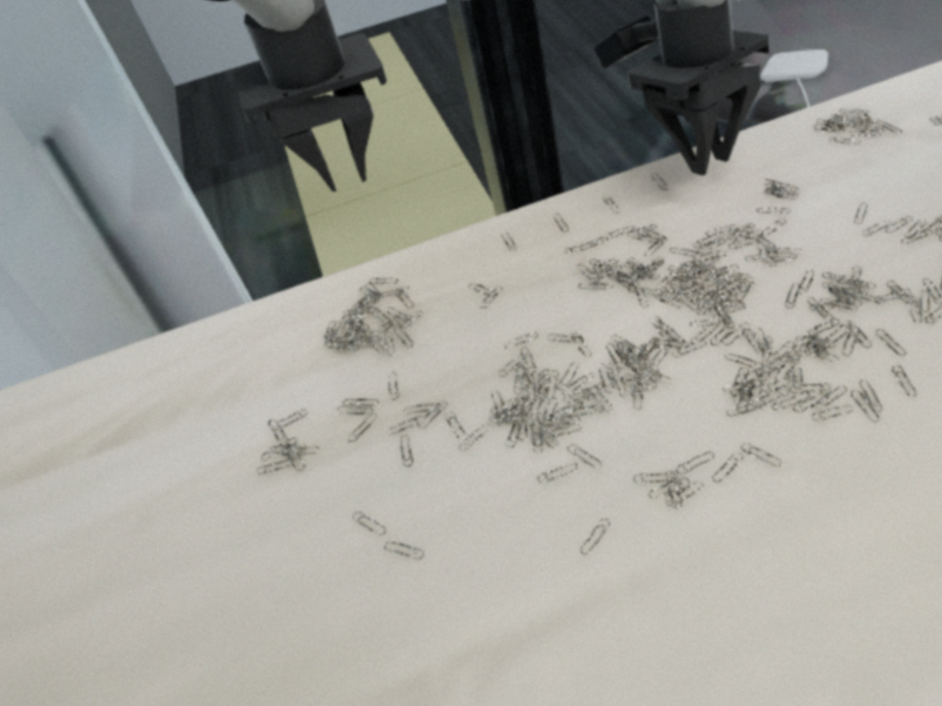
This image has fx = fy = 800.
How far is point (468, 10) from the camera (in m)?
1.038
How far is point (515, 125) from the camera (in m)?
1.175
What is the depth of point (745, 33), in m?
0.656
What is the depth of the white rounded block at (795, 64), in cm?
121.9
